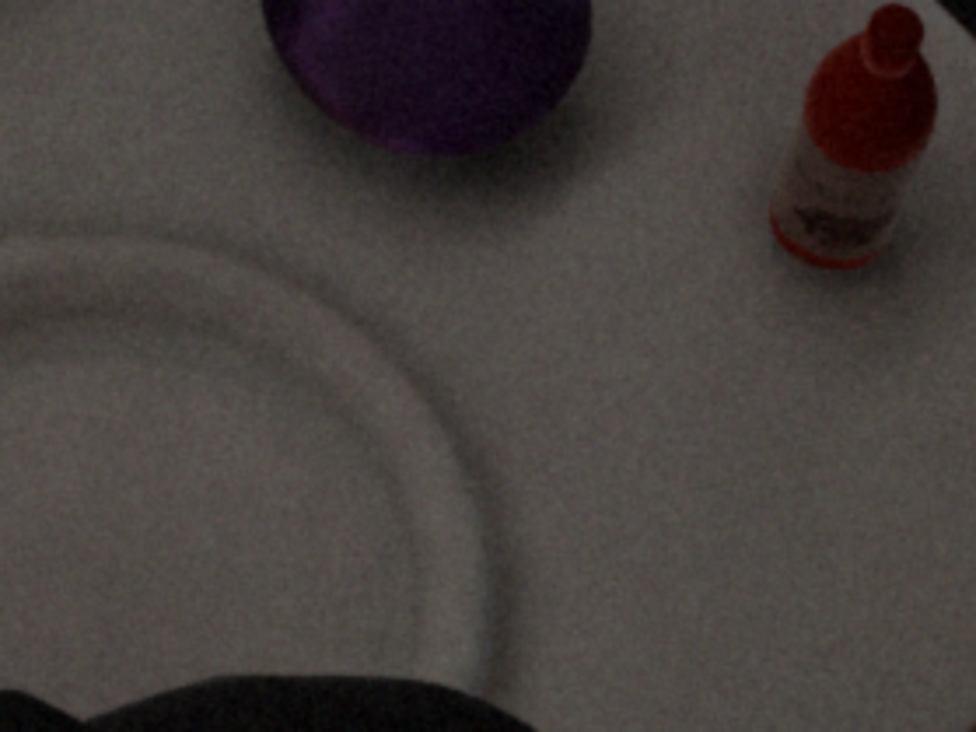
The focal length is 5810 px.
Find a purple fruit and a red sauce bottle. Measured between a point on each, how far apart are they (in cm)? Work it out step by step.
Purple fruit: at (376, 22), depth ≈ 138.3 cm
Red sauce bottle: at (820, 201), depth ≈ 139.9 cm
Offset across the image ≈ 11.5 cm
Depth offset = 139.9 - 138.3 = 1.6 cm
Straight-line distance = √(offset across the image² + depth offset²) = √(11.5² + 1.6²) = 11.6 cm
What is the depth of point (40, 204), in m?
1.405
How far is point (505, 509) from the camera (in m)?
1.387
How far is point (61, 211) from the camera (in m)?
1.405
